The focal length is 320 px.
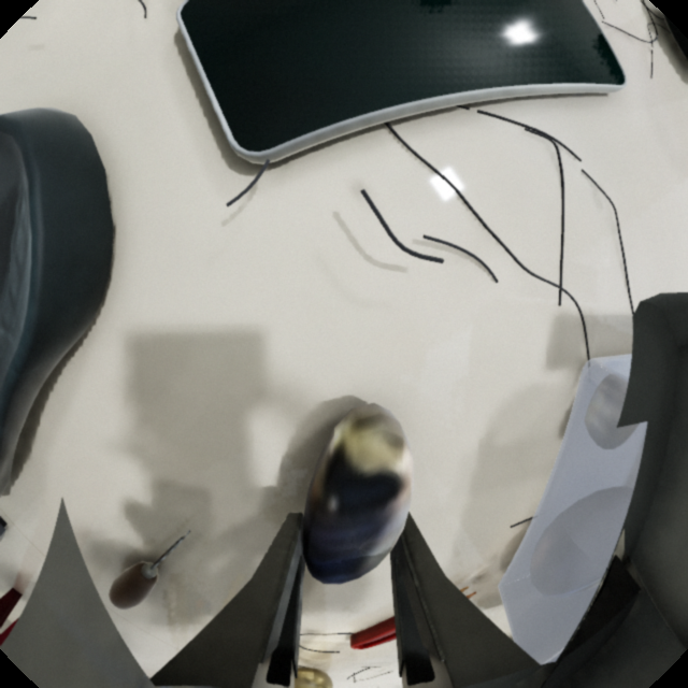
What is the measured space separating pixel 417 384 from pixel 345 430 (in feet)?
0.115

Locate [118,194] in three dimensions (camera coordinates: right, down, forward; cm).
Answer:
(-7.7, -5.1, 8.0)

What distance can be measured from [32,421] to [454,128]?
0.226 metres

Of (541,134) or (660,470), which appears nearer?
(660,470)

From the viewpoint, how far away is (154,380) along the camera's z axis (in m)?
0.101

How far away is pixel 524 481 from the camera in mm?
127

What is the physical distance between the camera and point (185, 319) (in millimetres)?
95

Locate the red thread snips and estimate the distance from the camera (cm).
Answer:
(369, 638), 15.6 cm

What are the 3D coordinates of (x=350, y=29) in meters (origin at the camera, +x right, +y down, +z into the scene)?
(0.002, -0.093, 0.061)

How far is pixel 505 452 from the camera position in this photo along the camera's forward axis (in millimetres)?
120

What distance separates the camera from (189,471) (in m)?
0.113

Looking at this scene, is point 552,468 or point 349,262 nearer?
point 349,262

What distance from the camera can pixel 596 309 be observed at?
0.103 m

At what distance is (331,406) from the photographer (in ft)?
0.352

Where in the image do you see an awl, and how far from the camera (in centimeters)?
[124, 590], 11.8 centimeters

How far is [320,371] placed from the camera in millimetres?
103

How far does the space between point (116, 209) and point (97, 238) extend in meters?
0.016

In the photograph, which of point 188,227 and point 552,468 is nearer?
point 188,227
